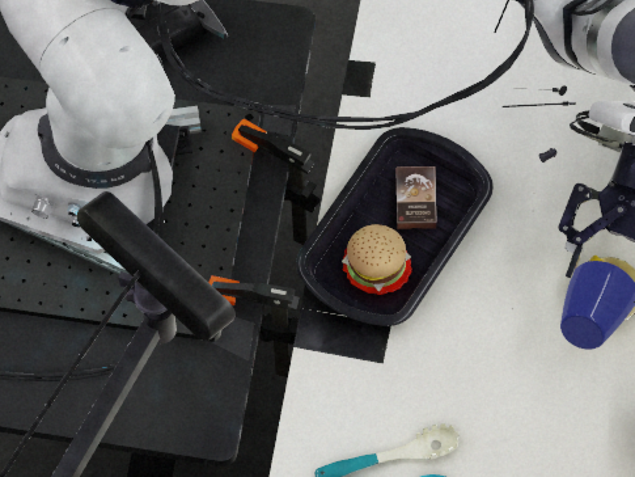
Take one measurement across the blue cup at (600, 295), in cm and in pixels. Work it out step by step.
True size ~ 10.0 cm
Opposite edges: (587, 349), (609, 263)
Apparent size = sqrt((609 - 587)**2 + (349 - 263)**2) = 89 px
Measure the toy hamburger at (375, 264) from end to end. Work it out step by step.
True size ~ 8.2 cm
Opposite edges: (363, 290), (393, 229)
Apparent size = sqrt((393 - 363)**2 + (290 - 229)**2) = 68 px
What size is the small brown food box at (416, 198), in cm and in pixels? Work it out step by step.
True size ~ 7.7 cm
Opposite edges: (416, 166), (416, 227)
Apparent size = 227 - 166 = 61 px
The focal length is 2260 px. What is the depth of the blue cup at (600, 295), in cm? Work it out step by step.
Distance from the camera = focal length * true size / apparent size = 2260 * 10.0 / 89 = 253.9 cm
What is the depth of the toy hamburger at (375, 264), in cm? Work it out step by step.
Distance from the camera = focal length * true size / apparent size = 2260 * 8.2 / 68 = 272.5 cm
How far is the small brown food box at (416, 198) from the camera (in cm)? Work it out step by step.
Distance from the camera = focal length * true size / apparent size = 2260 * 7.7 / 61 = 285.3 cm
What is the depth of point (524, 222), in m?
2.688
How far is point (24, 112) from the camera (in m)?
2.782
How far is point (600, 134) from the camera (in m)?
2.606
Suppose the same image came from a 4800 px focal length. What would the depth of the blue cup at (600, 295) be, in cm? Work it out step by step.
Distance from the camera = focal length * true size / apparent size = 4800 * 10.0 / 89 = 539.3 cm
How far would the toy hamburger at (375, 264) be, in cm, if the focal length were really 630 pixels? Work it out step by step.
Distance from the camera = focal length * true size / apparent size = 630 * 8.2 / 68 = 76.0 cm
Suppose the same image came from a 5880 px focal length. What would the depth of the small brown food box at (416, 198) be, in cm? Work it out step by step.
Distance from the camera = focal length * true size / apparent size = 5880 * 7.7 / 61 = 742.2 cm
